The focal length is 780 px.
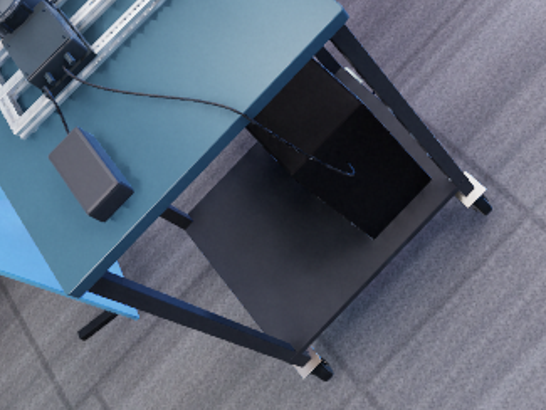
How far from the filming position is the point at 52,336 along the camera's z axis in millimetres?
2104

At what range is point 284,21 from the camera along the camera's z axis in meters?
1.08

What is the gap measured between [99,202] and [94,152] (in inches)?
3.16

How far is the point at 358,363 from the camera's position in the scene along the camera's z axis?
162.8cm

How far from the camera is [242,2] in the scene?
113.0 cm

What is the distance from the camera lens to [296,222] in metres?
1.66

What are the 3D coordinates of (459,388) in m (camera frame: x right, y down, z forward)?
(0.364, 0.363, 1.493)

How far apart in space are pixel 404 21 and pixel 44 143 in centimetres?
99.4

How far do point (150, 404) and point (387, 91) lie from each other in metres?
1.03

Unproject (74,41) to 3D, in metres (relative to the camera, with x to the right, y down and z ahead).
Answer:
(-0.277, -0.234, 1.186)

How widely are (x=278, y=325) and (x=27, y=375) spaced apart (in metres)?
0.82

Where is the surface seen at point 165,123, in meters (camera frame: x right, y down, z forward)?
(-0.144, -0.112, 1.120)

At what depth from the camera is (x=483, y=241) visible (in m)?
1.58

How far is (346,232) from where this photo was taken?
1.58 m

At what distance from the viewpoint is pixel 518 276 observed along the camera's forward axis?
1509 millimetres

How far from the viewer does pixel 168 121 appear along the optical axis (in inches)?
44.00

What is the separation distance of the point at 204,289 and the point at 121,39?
2.717 feet
